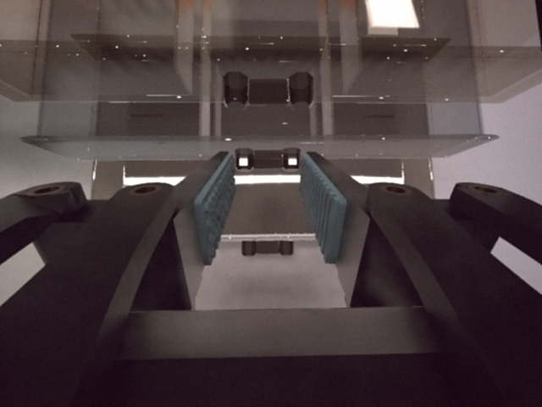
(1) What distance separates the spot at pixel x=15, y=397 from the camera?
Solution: 13 mm
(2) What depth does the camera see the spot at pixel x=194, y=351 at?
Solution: 22 mm
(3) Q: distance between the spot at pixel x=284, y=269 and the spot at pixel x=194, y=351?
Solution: 143 mm
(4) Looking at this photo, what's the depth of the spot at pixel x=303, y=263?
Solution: 160 mm
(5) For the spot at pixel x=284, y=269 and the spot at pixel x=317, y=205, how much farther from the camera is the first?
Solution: 82 mm
